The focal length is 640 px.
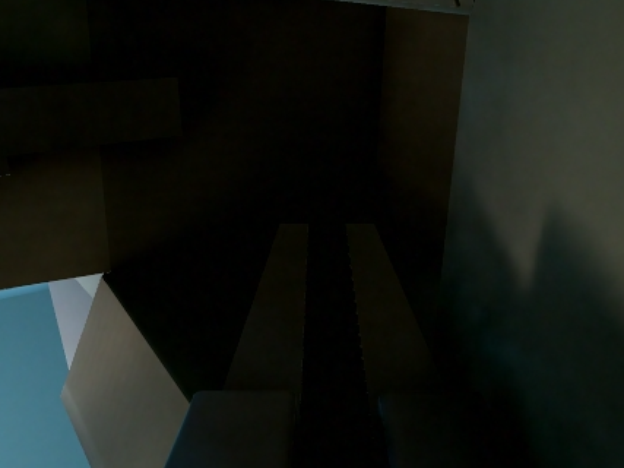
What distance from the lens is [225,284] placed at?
0.627ft

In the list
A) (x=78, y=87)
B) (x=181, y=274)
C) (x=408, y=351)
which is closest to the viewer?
(x=408, y=351)

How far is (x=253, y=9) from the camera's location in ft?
0.64

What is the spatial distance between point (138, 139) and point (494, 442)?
0.529ft

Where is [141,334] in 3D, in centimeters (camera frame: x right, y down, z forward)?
(-4.4, 2.6, 16.2)

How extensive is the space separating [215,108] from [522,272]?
172mm

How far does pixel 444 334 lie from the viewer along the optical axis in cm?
6.0

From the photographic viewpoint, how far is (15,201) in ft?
0.57

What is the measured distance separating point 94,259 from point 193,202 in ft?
0.11

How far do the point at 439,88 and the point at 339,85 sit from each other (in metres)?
0.03

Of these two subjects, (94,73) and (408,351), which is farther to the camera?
(94,73)

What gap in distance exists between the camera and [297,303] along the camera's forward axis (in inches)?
2.38

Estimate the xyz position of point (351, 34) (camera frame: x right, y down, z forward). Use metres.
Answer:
(0.013, -0.065, 0.215)

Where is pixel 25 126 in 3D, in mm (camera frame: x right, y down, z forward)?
(-72, -27, 161)

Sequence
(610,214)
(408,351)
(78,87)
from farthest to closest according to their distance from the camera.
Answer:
(78,87) > (408,351) > (610,214)

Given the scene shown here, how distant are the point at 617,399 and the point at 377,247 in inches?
2.12

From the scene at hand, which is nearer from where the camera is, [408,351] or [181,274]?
[408,351]

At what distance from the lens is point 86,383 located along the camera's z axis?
0.18 metres

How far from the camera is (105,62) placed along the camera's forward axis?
17.6 cm

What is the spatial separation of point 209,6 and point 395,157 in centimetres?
8.0

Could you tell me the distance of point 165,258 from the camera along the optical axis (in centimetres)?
20.1

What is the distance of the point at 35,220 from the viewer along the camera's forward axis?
17.7cm

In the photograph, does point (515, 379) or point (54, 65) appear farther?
point (54, 65)
